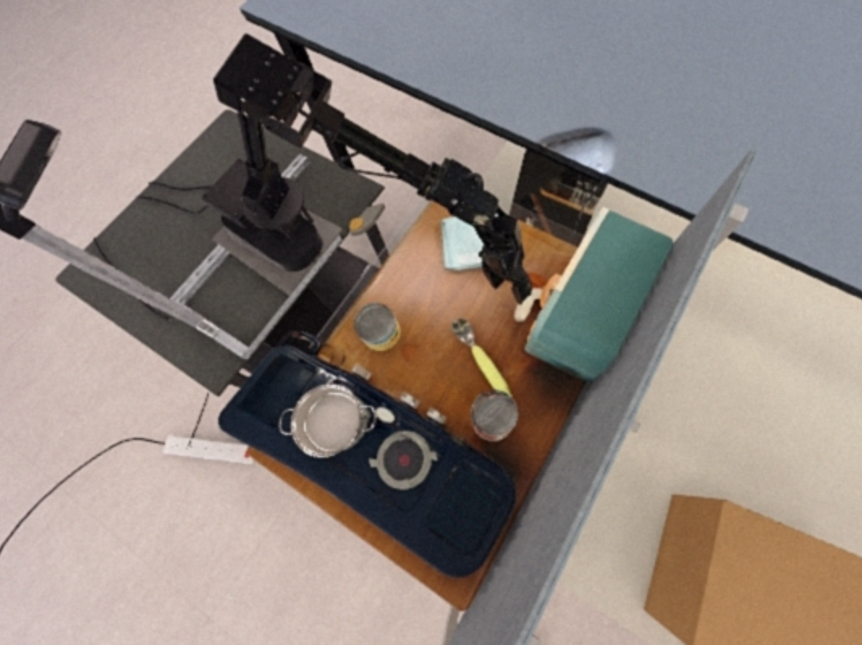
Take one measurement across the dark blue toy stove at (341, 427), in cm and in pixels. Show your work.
Real size ≈ 44.1 cm
Edges: (254, 371), (501, 532)
Size in the image = √((501 - 254)² + (532 - 371)²) = 295 px
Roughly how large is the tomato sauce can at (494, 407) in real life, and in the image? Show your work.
Real size ≈ 7.0 cm
Edges: (494, 389), (494, 441)
Size in the image = 441 - 389 = 52 px
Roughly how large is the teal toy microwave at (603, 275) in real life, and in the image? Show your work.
Real size ≈ 23.7 cm
Edges: (558, 367), (631, 219)
Size in the image = √((631 - 558)² + (367 - 219)²) = 165 px
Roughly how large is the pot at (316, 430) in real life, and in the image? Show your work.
Real size ≈ 10.1 cm
Edges: (297, 445), (355, 397)
Size in the image = √((355 - 297)² + (445 - 397)²) = 75 px
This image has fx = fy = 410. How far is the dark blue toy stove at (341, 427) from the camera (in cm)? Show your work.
Distance = focal length × real size / size in the image = 410 × 44.1 / 295 = 61.3 cm
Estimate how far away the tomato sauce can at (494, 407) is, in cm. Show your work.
Distance = focal length × real size / size in the image = 410 × 7.0 / 52 = 55.2 cm
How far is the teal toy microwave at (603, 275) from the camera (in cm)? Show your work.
Distance = focal length × real size / size in the image = 410 × 23.7 / 165 = 58.9 cm
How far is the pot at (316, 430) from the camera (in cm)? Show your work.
Distance = focal length × real size / size in the image = 410 × 10.1 / 75 = 55.2 cm
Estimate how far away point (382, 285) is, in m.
0.739
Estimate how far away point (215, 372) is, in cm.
73.9
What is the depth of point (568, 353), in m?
0.560
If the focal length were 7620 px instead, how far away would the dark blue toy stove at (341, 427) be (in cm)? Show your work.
Distance = focal length × real size / size in the image = 7620 × 44.1 / 295 = 1139.1 cm
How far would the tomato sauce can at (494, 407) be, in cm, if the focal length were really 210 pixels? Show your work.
Distance = focal length × real size / size in the image = 210 × 7.0 / 52 = 28.3 cm
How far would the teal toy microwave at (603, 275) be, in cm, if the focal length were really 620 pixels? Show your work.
Distance = focal length × real size / size in the image = 620 × 23.7 / 165 = 89.1 cm
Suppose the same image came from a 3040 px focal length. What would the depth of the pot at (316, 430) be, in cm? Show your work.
Distance = focal length × real size / size in the image = 3040 × 10.1 / 75 = 409.4 cm
